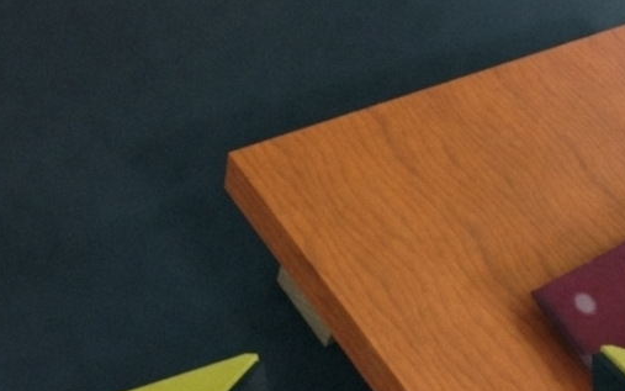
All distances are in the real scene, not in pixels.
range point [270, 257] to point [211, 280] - 3 centimetres
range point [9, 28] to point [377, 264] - 25 centimetres
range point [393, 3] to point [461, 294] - 29 centimetres
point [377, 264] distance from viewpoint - 23 centimetres
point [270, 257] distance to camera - 31 centimetres
